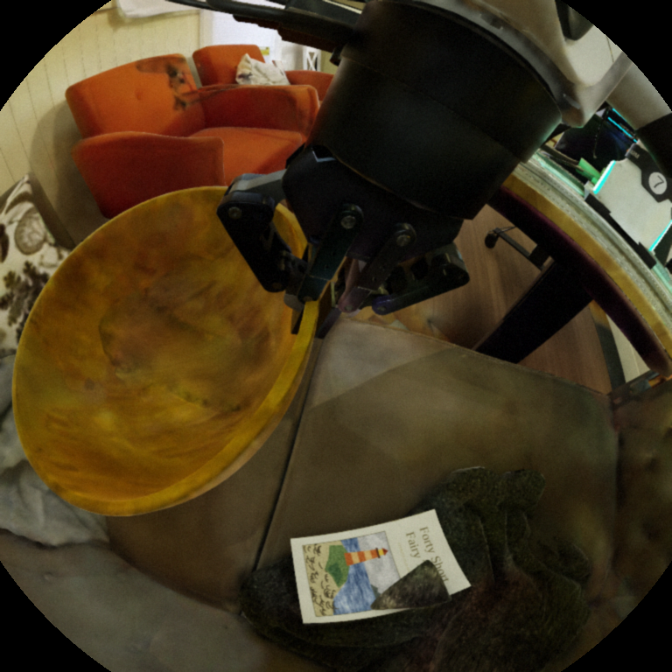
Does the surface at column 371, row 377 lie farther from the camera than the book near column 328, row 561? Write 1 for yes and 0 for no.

1

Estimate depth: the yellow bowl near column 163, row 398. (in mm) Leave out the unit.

243

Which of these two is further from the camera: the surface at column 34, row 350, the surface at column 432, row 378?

surface at column 432, row 378

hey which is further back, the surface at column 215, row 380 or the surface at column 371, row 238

surface at column 215, row 380

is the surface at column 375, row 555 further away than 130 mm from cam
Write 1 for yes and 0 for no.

1

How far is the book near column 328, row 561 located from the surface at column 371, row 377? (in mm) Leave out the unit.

288

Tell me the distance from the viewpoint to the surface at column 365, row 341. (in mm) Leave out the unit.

493

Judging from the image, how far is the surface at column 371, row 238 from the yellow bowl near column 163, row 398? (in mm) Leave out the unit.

254

